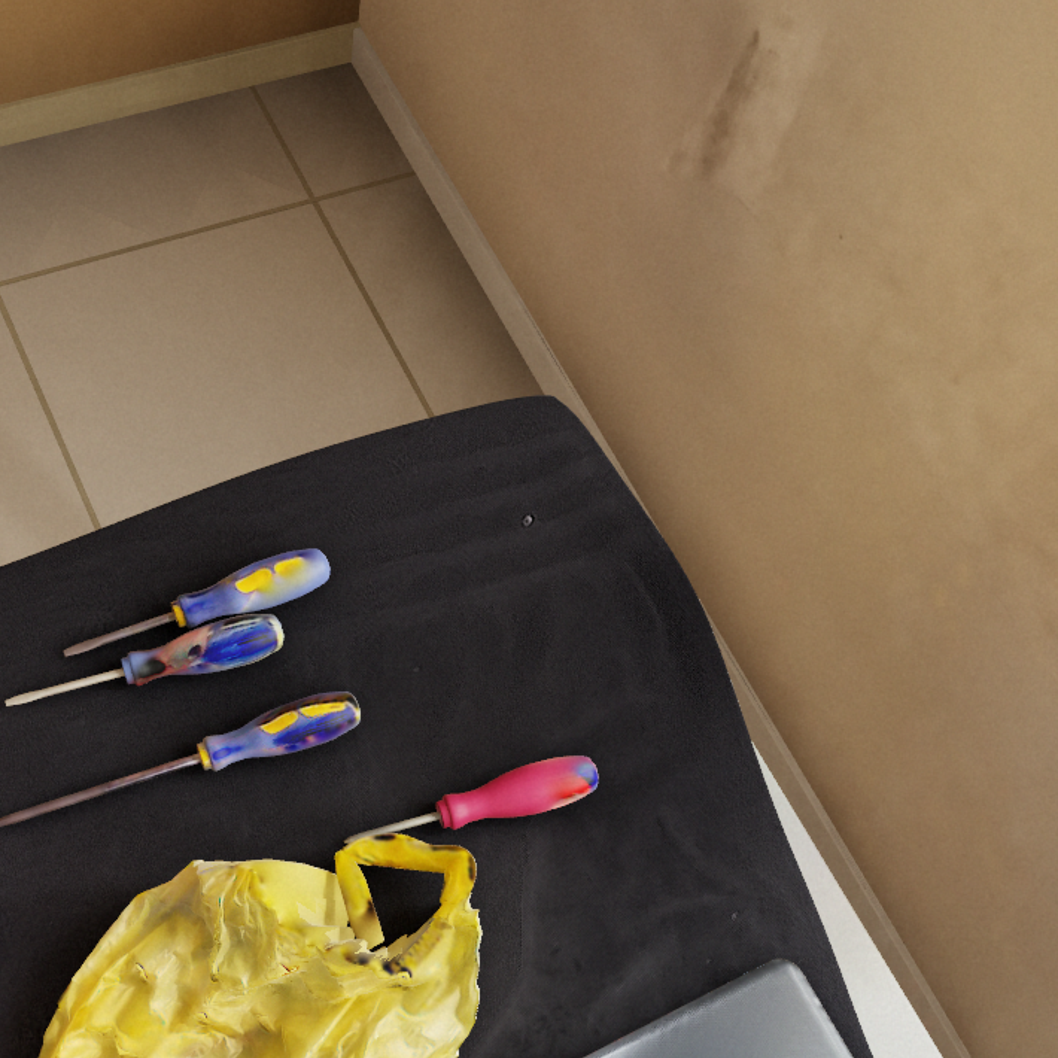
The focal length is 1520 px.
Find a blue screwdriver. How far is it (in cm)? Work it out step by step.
Location: (252, 644)
Endpoints: (7, 698), (282, 630)
Apparent span = sqrt((282 - 7)**2 + (698 - 630)**2) = 283 px
Physical span ~ 16.7 cm
Depth = focal length * physical span / apparent span = 1520 * 16.7 / 283 = 89.7 cm
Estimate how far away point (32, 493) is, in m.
1.843
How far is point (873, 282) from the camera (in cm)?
132.4
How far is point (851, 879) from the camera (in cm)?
169.6
